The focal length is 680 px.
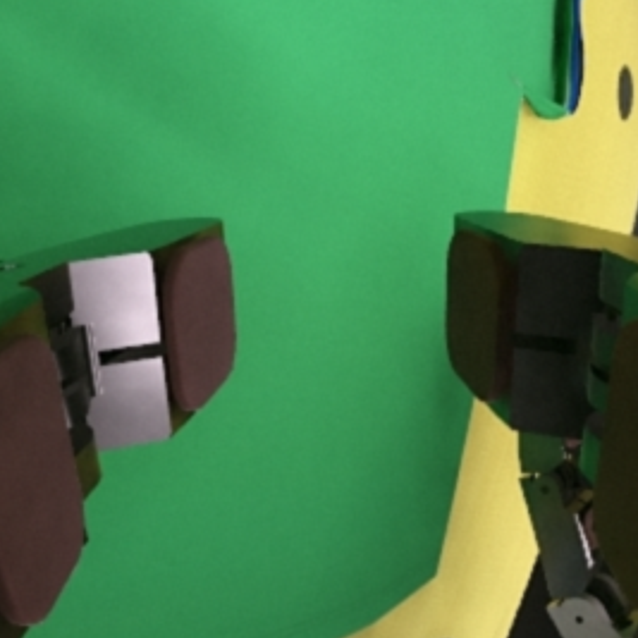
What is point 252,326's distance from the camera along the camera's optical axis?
0.264m

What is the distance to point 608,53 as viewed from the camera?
57.0 centimetres

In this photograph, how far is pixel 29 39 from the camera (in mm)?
171

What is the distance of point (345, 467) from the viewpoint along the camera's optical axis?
332 millimetres

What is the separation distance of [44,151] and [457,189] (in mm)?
248

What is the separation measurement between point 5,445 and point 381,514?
33.2 centimetres

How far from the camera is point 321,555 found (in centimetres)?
33.0

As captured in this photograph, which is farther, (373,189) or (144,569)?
(373,189)

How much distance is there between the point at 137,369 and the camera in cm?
10.9

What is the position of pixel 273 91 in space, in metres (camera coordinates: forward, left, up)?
(0.251, 0.018, 0.088)

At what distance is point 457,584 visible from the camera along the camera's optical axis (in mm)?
496

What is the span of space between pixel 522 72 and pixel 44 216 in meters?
0.339

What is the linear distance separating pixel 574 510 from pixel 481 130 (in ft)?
0.736

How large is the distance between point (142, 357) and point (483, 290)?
2.35 inches

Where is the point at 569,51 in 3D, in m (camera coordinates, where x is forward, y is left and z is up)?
(0.439, -0.176, 0.197)

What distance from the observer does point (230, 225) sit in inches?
9.69

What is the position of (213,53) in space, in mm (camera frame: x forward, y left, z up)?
(225, 37, 94)

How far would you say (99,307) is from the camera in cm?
10.5

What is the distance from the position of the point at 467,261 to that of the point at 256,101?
0.149m
